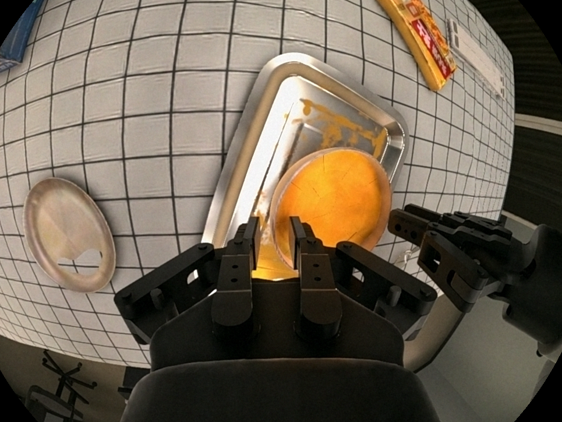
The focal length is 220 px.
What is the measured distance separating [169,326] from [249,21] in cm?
23.1

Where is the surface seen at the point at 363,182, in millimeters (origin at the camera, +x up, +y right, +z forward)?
(26, 74, 187)

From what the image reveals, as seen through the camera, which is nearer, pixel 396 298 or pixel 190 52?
pixel 396 298

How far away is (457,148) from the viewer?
27.9 cm

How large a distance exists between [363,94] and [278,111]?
0.288 feet

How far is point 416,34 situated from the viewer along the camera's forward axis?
0.571 ft

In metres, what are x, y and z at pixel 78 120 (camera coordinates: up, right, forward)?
(0.085, -0.190, 0.133)

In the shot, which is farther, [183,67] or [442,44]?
[442,44]

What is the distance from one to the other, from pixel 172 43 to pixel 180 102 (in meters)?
0.059

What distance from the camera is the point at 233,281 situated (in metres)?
0.078

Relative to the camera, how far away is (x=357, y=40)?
18.1 centimetres

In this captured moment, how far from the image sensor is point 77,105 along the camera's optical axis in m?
0.127

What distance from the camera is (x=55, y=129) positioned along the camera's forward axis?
4.90 inches

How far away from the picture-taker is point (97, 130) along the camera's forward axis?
0.144 m

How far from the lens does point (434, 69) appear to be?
197mm

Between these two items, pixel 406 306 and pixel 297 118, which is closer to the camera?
pixel 406 306

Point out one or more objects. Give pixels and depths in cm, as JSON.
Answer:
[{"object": "silver plate", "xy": [52, 208], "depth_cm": 14.5}, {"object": "long flat white block", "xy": [465, 47], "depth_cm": 20.5}]

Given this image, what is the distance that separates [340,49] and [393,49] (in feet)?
0.277
